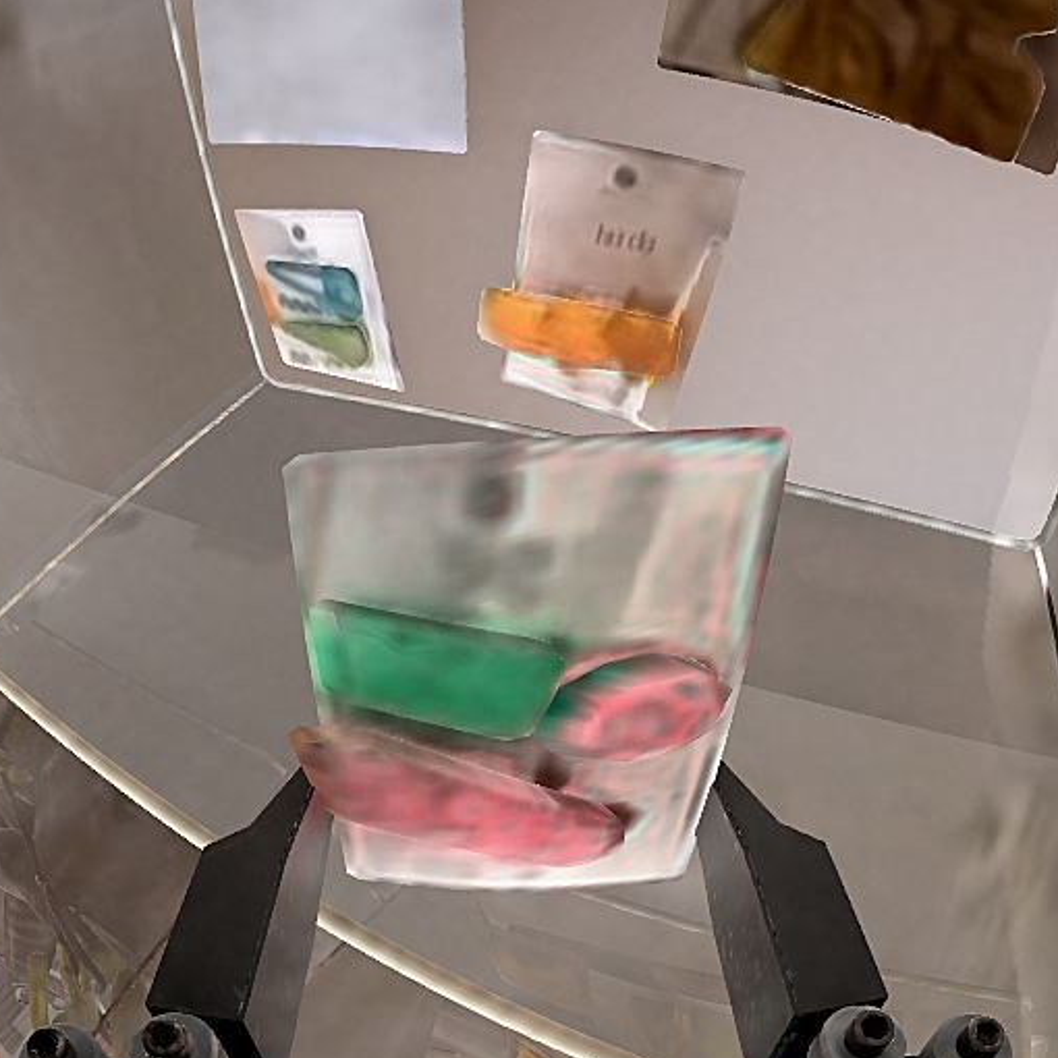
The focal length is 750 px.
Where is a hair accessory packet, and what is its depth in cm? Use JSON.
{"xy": [492, 639], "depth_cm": 8.6}
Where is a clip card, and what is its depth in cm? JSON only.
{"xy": [654, 262], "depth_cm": 20.0}
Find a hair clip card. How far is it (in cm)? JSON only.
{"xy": [335, 337], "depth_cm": 27.0}
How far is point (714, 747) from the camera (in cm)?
10.1
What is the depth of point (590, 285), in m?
0.214
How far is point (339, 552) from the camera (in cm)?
8.2
